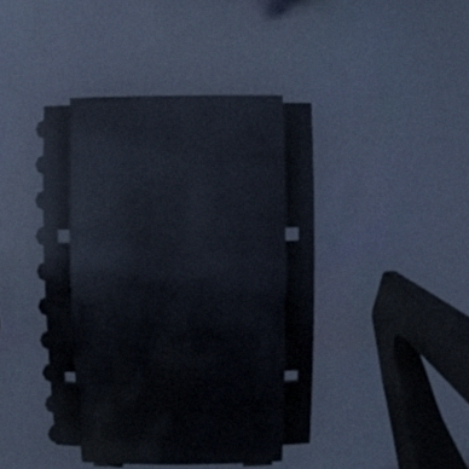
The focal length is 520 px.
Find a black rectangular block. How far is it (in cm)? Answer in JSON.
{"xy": [202, 192], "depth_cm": 11.9}
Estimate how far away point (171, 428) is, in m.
0.116
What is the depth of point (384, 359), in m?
0.106
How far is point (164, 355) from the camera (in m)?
0.117
